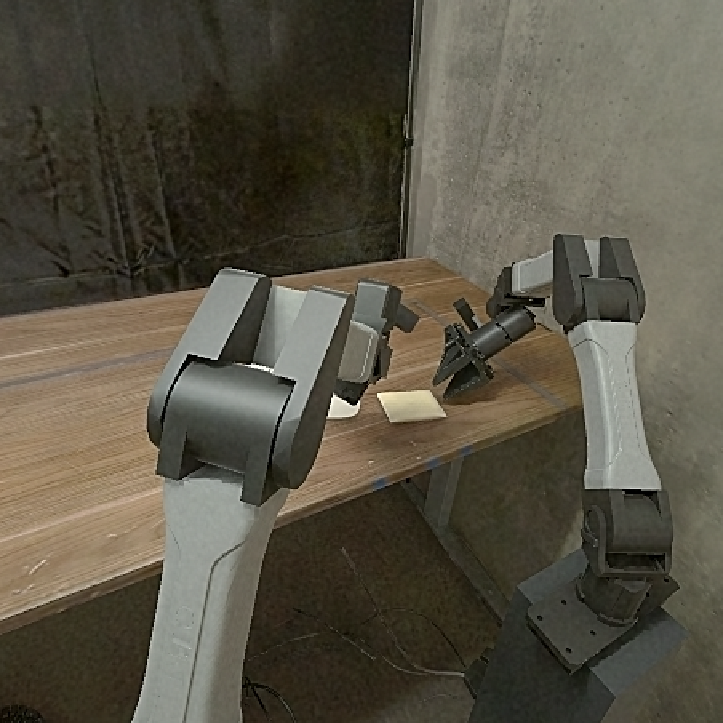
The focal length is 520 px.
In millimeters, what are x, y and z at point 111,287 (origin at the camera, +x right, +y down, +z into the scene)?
(-574, -174, 1165)

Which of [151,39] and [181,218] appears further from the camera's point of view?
[181,218]

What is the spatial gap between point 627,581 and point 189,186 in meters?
1.080

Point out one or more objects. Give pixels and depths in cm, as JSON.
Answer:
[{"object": "pale yellow sponge", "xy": [399, 402], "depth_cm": 92.3}]

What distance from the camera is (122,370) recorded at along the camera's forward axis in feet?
3.151

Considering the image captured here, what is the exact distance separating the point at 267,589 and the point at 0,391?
3.269 ft

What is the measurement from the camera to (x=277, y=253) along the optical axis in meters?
1.357

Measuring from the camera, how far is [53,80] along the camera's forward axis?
0.915 meters

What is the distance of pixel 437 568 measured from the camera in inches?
66.75

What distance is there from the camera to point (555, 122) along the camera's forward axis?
110.7 centimetres

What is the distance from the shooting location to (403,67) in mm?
1310

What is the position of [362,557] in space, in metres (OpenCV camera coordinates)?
(-0.001, 0.617, 1.704)

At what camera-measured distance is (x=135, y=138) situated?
1030 mm

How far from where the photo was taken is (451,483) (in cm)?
168.3

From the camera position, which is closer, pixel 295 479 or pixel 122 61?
pixel 295 479

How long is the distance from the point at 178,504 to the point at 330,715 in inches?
50.56

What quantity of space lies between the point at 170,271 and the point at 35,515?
682 millimetres

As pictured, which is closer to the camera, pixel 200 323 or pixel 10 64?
pixel 200 323
